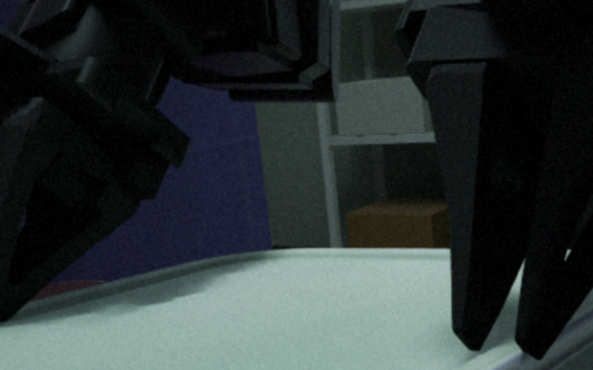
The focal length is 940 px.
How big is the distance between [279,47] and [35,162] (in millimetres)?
208

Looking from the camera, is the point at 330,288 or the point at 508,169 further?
the point at 330,288

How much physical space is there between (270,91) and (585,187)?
0.518m

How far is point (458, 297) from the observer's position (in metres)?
0.258

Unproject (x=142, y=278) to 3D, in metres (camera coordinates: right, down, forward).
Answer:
(-0.075, 0.045, 0.457)

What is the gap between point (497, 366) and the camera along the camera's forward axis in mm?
240

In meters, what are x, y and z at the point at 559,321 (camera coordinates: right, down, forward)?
(0.073, 0.038, 0.257)

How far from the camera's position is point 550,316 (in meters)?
0.252

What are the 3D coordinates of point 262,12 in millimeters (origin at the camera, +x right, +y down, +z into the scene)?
(-18, -92, 504)

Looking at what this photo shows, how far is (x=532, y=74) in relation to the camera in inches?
10.56

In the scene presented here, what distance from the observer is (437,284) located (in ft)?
1.240

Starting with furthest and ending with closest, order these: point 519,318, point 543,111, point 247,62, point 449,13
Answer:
point 247,62, point 543,111, point 449,13, point 519,318

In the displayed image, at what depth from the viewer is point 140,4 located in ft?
1.407

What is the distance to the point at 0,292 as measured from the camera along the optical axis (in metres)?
0.386

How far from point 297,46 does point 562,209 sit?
396mm

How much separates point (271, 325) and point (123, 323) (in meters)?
0.065

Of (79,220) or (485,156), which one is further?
(79,220)

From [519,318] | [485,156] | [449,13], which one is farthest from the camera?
[449,13]

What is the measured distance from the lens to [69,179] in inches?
15.93

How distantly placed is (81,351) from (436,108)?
0.490ft

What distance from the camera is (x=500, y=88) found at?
0.276 metres

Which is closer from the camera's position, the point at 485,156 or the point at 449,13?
the point at 485,156

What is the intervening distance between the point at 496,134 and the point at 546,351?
0.212ft
